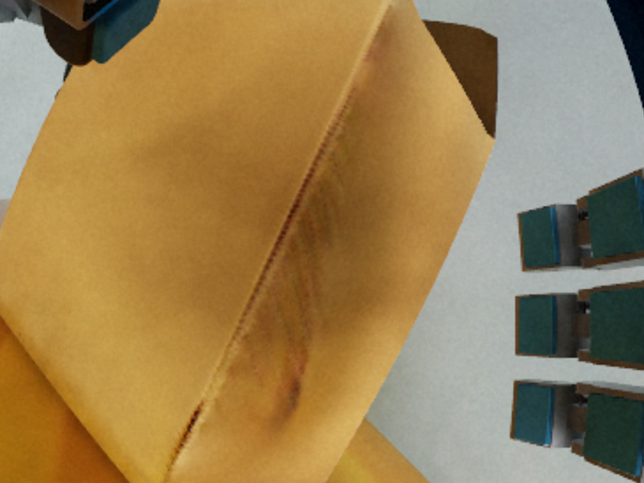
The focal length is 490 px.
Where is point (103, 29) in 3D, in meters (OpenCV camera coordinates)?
(-0.044, -0.048, 0.093)

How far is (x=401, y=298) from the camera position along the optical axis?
23.6 centimetres

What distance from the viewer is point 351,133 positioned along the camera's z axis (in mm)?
168

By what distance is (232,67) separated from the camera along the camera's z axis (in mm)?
199

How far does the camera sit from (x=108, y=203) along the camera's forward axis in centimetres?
21.7

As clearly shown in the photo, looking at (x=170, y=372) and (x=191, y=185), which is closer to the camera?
(x=170, y=372)

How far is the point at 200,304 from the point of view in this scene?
0.170 m

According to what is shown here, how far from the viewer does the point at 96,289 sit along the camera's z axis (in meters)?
0.205

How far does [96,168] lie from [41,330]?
3.57 inches

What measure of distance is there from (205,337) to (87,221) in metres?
0.106

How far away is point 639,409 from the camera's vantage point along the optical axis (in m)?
0.121

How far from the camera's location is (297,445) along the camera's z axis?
211mm

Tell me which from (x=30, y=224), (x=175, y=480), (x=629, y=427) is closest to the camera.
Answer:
(x=629, y=427)

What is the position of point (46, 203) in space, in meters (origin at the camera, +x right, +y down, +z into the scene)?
(-0.156, -0.027, 0.252)

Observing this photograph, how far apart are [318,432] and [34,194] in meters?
0.218

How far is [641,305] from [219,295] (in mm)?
138

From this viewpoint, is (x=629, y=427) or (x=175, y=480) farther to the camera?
(x=175, y=480)

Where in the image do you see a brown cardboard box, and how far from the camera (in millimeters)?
(163, 205), 195 millimeters
